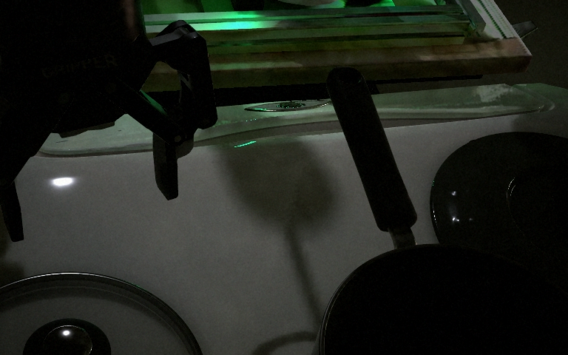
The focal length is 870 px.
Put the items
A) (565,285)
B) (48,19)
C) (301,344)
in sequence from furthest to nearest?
(565,285)
(301,344)
(48,19)

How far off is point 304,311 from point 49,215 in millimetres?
214

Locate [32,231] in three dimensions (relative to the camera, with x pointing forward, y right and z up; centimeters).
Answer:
(66.8, -19.3, -4.1)

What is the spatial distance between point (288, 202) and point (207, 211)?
2.75 inches

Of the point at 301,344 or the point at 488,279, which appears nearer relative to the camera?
the point at 488,279

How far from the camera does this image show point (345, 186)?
2.477ft

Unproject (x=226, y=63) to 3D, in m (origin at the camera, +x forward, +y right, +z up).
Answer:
(1.055, -0.070, 0.138)

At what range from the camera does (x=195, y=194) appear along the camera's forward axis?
721 millimetres

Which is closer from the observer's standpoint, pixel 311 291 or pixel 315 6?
pixel 311 291

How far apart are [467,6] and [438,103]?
0.323m

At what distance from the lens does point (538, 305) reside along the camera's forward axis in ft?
1.870

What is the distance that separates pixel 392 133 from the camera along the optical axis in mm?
819

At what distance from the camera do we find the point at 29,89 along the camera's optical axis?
44.4cm

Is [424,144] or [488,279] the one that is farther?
[424,144]

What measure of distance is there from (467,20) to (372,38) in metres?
0.131

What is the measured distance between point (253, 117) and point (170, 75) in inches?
8.66

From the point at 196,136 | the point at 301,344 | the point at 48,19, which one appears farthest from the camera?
the point at 196,136

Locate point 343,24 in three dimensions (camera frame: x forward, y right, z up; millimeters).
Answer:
(1086, 75, 191)

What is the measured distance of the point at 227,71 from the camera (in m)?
1.049

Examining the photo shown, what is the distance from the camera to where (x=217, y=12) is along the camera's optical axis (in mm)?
1067

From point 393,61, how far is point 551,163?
36.8 centimetres

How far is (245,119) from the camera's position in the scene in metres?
0.841

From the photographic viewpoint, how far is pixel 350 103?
62.2 centimetres
